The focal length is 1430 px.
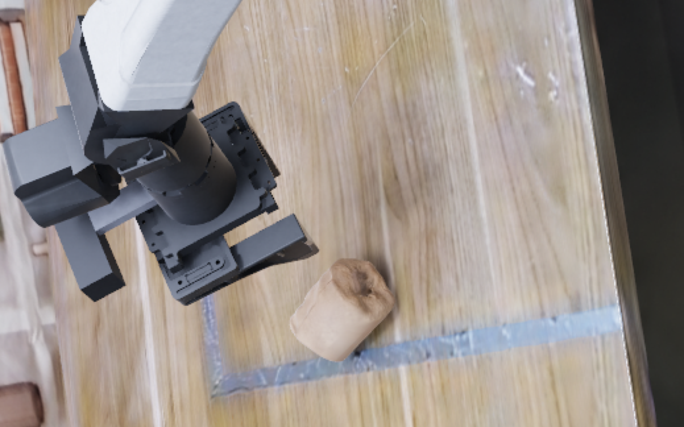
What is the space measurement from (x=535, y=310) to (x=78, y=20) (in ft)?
1.40

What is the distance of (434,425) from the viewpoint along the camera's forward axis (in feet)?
3.74

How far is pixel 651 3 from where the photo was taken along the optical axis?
2039 millimetres

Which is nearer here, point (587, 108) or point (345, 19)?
point (587, 108)

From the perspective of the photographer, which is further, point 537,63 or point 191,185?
point 537,63

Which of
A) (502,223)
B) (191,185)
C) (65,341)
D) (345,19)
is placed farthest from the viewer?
(65,341)

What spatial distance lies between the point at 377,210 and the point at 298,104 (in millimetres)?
139

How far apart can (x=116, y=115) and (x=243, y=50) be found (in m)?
0.53

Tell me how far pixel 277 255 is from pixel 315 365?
0.756 feet

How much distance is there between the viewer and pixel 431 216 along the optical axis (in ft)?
3.77

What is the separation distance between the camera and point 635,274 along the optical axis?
6.699ft

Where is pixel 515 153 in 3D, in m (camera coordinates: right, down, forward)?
(0.132, -0.046, 1.088)

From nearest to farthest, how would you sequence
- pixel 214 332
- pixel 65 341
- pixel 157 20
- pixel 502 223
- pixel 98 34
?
pixel 157 20 → pixel 98 34 → pixel 502 223 → pixel 214 332 → pixel 65 341

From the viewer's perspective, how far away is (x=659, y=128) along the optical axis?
6.633 ft

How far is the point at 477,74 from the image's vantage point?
3.671ft

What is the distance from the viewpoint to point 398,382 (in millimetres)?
1170

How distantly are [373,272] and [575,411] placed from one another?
214 millimetres

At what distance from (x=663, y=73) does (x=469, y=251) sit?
99.4 cm

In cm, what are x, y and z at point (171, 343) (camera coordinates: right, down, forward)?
(-16.7, 12.7, 139.5)

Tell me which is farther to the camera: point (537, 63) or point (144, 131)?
point (537, 63)

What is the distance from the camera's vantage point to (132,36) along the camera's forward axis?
772 millimetres

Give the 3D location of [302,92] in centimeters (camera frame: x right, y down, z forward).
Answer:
(-3.5, -10.7, 126.8)

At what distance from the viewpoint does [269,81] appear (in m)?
1.30
